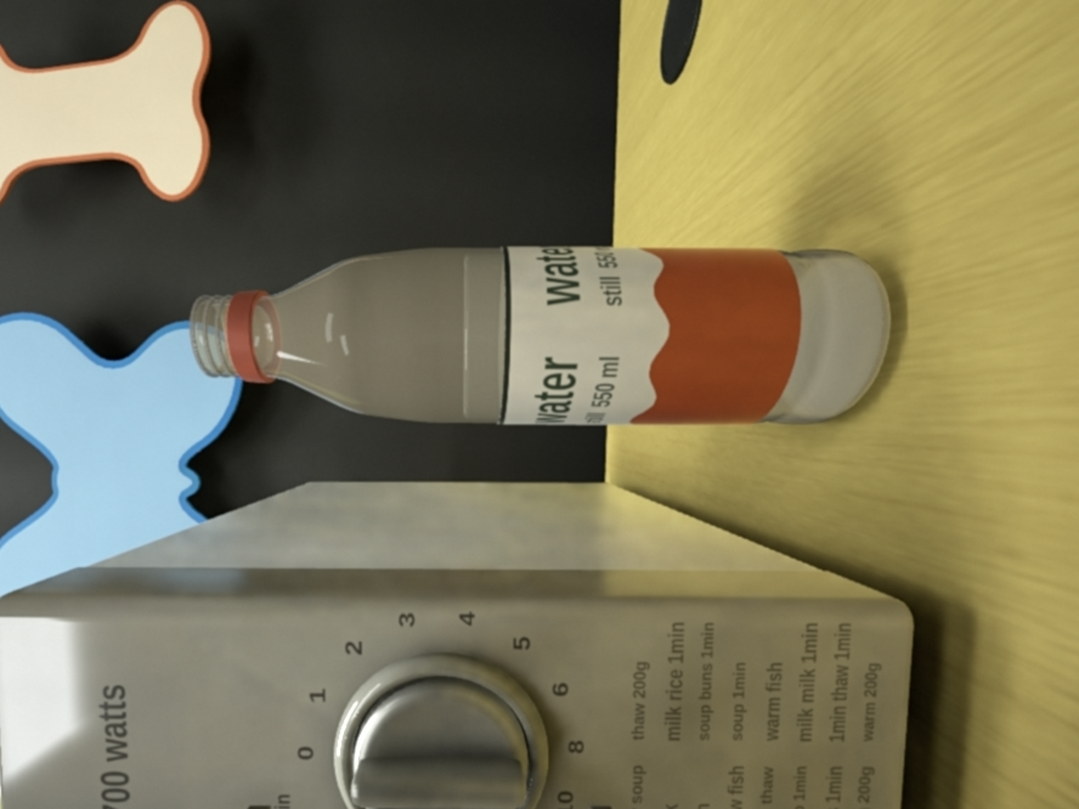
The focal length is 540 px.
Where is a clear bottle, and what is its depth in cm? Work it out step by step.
Location: (379, 307)
Opposite edges: (189, 335), (889, 335)
Size in the image = 889 − 189 = 700 px
True size ≈ 21.3 cm
Depth = focal length × true size ÷ size in the image = 540 × 21.3 ÷ 700 = 16.4 cm
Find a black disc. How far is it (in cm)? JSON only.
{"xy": [681, 29], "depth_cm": 31.9}
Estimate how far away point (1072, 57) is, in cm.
11.5
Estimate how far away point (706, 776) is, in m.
0.138
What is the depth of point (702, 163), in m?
0.294
